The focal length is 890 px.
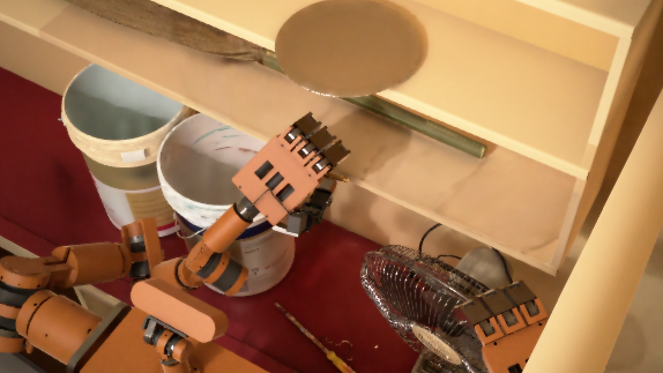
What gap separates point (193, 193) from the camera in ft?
7.40

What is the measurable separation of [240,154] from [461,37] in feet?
2.64

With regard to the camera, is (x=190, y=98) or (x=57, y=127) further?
(x=57, y=127)

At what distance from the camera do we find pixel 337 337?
217.4 cm

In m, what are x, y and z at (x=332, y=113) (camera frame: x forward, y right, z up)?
(1.871, 0.001, 0.153)

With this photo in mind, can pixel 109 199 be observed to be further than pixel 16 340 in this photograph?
Yes

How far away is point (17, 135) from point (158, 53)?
0.82 metres

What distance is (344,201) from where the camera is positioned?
2.28 m

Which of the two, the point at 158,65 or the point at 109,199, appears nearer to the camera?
the point at 158,65

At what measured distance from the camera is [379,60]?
1.56 meters

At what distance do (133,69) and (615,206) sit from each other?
122.8 cm

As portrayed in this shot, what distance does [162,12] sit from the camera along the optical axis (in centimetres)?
198.6

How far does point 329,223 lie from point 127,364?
0.98 m

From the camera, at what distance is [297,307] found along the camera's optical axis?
7.313ft

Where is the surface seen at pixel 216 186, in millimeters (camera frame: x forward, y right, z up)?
(2307, -296, 0)

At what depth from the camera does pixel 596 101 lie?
4.895ft

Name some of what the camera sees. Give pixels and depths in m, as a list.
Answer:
- long yellow handled screwdriver [335,358]: 2.119 m
- round brown plate [357,57]: 1.568 m

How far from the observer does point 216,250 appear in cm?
166.7
